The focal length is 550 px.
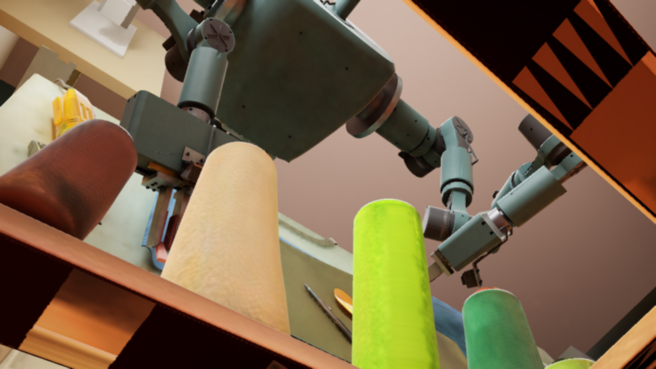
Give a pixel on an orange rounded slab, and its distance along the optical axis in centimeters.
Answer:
[348,303], 98.2 centimeters

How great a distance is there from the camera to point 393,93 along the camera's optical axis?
1147mm

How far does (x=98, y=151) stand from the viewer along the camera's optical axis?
239mm

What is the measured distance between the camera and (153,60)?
6.650 ft

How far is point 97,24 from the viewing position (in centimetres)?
188.4

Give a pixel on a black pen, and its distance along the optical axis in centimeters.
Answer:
(348, 335), 89.2 centimeters

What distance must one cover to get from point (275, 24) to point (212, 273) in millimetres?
835

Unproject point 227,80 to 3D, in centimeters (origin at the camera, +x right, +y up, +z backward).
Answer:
(-19.5, 20.1, -106.5)

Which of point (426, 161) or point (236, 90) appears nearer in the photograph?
point (236, 90)

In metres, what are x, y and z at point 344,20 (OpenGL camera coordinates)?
(0.032, 0.325, -1.094)

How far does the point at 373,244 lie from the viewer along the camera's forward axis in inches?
13.78

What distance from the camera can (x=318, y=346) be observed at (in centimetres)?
82.4

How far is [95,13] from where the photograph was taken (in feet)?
6.51

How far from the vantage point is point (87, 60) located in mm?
1579

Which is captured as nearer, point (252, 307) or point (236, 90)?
point (252, 307)

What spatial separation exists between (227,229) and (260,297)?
45mm

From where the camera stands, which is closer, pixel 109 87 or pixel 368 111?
pixel 368 111

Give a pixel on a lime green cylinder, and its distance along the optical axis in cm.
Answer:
(378,281), 33.0 cm

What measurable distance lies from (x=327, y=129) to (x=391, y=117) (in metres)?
0.15

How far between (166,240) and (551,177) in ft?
1.64
